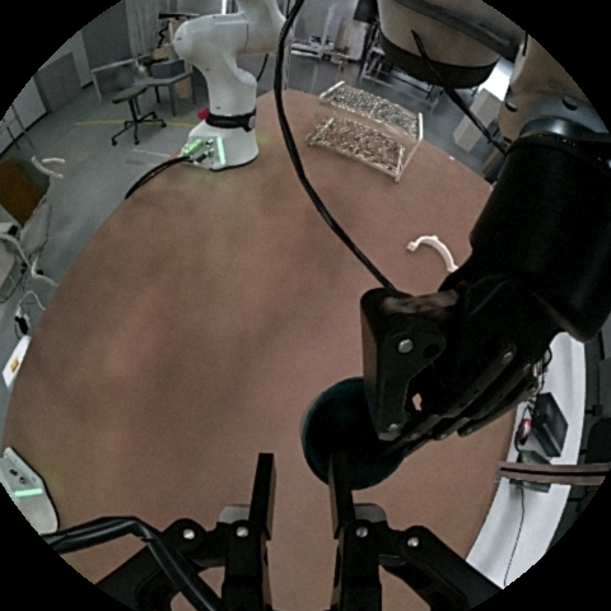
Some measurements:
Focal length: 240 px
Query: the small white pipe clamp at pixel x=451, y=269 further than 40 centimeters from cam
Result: yes
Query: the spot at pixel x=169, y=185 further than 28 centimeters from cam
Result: yes
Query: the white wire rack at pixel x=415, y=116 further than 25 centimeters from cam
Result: yes
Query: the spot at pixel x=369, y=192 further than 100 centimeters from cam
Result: no
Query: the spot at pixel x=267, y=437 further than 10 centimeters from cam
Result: yes
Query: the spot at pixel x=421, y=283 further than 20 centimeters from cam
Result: yes
